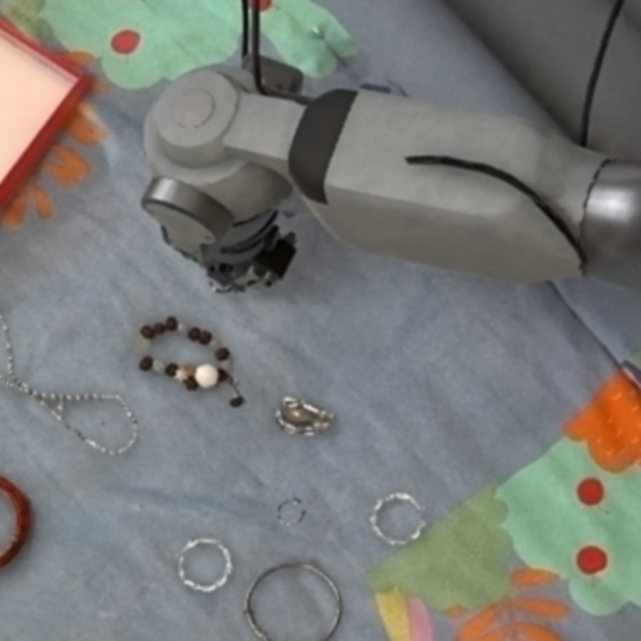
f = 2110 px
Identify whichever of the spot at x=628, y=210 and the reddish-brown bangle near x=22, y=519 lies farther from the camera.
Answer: the reddish-brown bangle near x=22, y=519
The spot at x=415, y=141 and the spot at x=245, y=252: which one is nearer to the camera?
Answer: the spot at x=415, y=141
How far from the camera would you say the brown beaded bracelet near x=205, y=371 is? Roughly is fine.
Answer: 5 feet
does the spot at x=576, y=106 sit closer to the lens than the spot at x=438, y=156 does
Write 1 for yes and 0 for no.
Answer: 0
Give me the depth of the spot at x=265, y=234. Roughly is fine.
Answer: 5 feet
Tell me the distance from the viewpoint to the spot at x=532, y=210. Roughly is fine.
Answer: 4 feet
